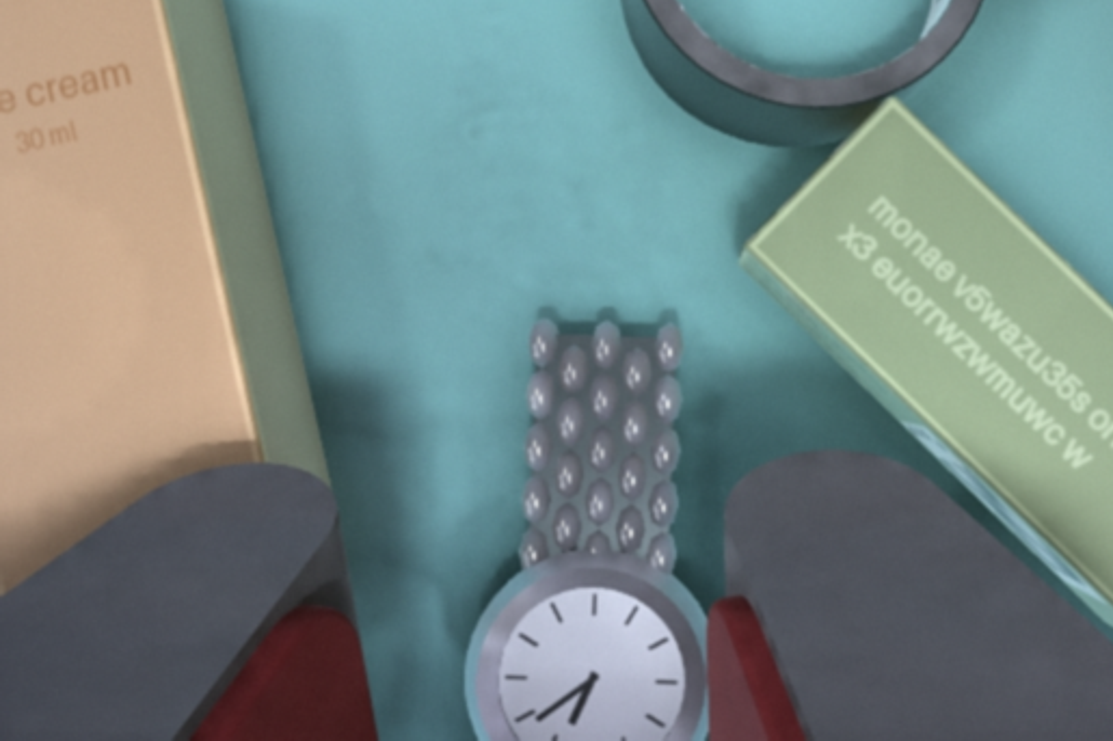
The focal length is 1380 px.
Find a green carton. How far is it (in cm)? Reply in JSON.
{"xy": [915, 256], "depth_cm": 13.5}
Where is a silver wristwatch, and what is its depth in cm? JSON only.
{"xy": [558, 629], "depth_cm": 14.6}
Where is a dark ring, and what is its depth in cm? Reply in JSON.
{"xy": [664, 55], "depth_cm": 14.6}
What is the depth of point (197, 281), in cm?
13.3
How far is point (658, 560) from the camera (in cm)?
14.6
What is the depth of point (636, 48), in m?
0.16
